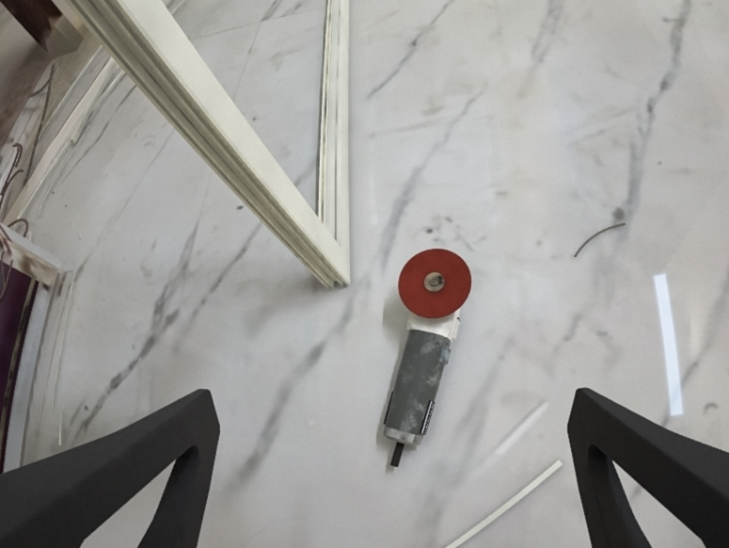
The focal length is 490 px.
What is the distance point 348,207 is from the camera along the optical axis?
0.829 meters

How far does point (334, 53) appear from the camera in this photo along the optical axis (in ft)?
3.140

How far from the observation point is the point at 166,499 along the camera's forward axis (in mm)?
98

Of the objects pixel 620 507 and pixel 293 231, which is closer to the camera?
pixel 620 507

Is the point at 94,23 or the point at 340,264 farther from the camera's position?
the point at 340,264

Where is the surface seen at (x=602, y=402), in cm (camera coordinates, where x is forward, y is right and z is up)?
(9.6, 5.2, -2.9)

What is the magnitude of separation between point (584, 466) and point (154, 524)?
9.9 centimetres

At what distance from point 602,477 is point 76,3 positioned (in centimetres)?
40.3

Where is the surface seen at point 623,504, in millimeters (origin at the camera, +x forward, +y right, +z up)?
(90, 56, -53)

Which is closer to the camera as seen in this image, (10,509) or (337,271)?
(10,509)

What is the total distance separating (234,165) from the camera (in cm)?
47.3

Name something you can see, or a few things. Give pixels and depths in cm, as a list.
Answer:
- thin cream strip [451,547]: 58.4 cm

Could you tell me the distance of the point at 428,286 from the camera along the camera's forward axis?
64.3 cm

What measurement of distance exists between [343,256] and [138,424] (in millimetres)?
676

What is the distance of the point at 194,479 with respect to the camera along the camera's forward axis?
0.333ft

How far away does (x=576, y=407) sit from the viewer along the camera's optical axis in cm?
10.8

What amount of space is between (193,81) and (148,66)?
0.043m

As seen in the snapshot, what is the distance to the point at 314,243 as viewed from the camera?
0.641 meters
